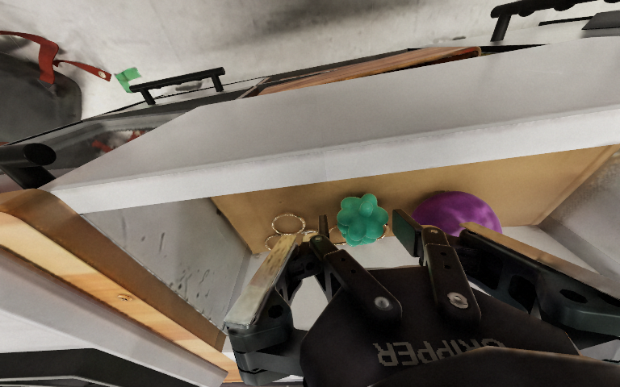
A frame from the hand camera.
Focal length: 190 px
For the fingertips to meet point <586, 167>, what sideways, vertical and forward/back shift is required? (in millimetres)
right by 182, up by 45 and forward by 7
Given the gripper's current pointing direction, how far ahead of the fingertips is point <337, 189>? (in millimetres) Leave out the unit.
9
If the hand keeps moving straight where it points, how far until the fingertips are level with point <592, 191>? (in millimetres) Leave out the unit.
7
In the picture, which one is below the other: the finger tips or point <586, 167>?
the finger tips
